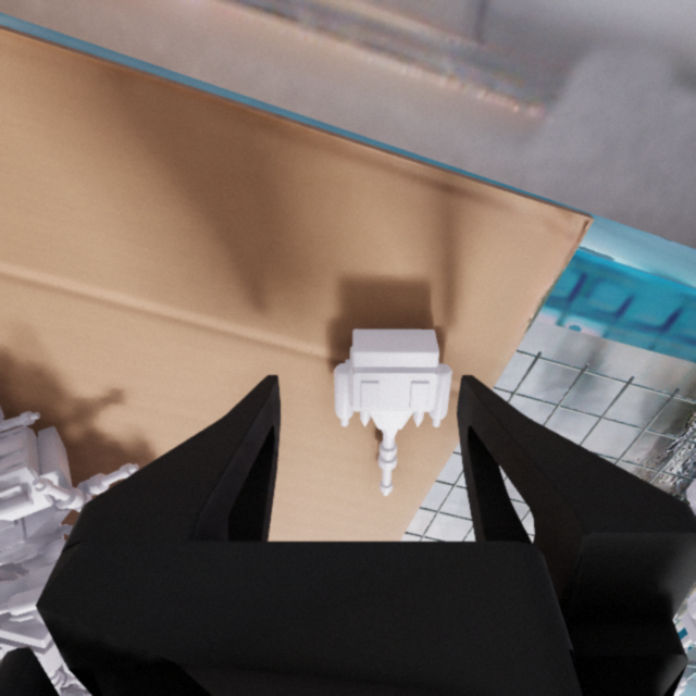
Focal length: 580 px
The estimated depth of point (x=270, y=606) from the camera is 78 millimeters.
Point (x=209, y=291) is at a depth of 166 millimeters.
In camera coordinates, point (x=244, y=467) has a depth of 117 millimeters.
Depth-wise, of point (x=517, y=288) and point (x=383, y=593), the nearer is point (x=383, y=593).
